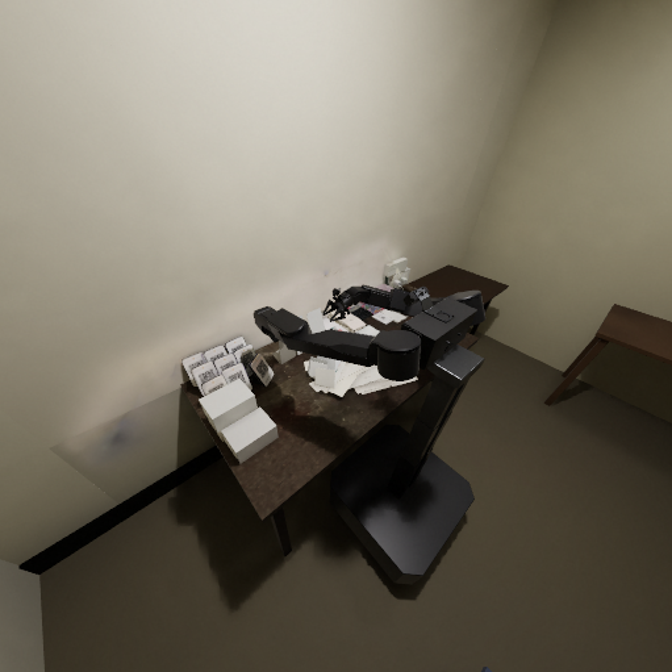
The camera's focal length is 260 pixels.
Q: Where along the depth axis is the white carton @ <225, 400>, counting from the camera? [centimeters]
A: ~99.4 cm.
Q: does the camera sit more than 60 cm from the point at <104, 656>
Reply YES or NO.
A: YES.
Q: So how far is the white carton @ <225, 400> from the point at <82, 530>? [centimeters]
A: ~115.4 cm.
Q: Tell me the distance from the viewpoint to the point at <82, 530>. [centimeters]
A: ~122.2 cm.
